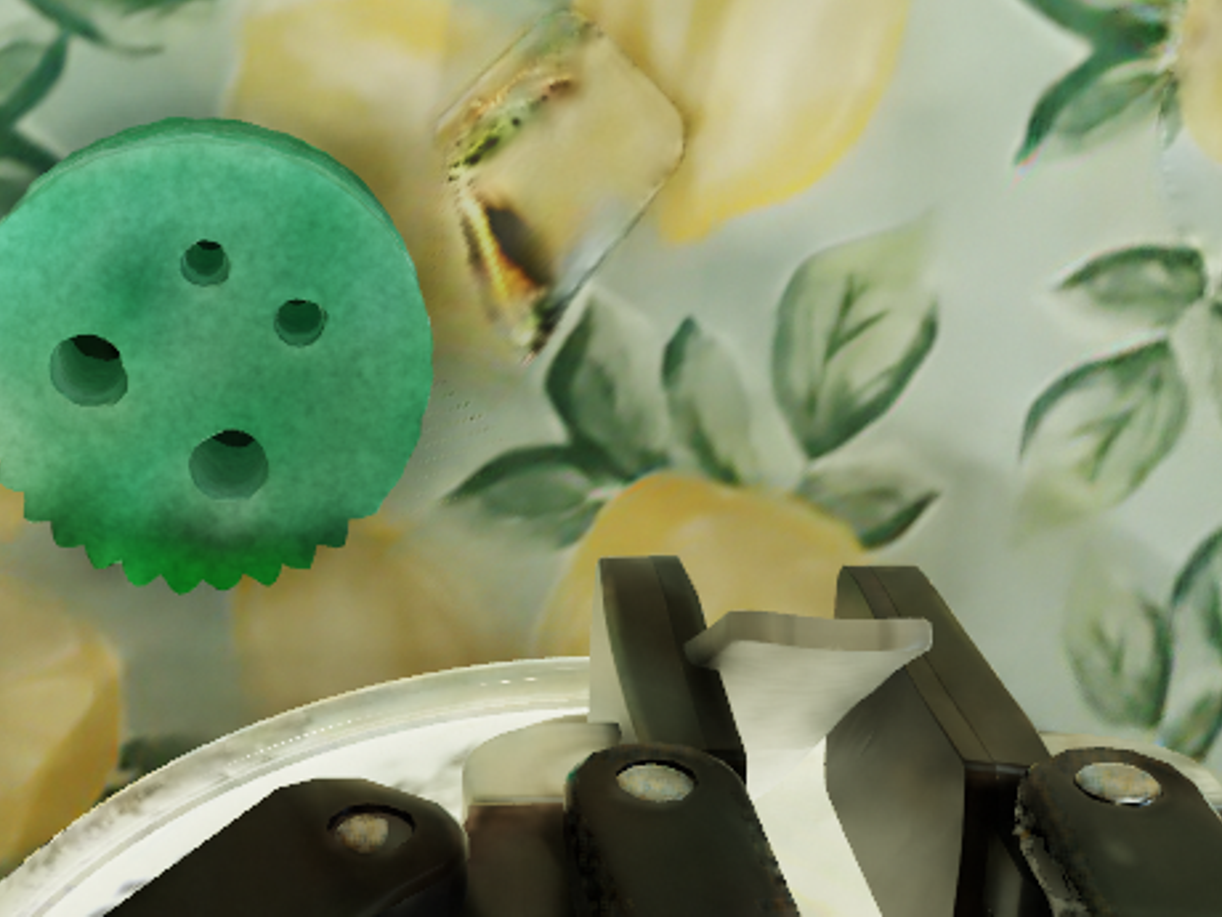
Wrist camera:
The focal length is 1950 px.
Question: Can I get the width of the green round scrubbing sponge, in centimeters?
Answer: 9.3 centimetres

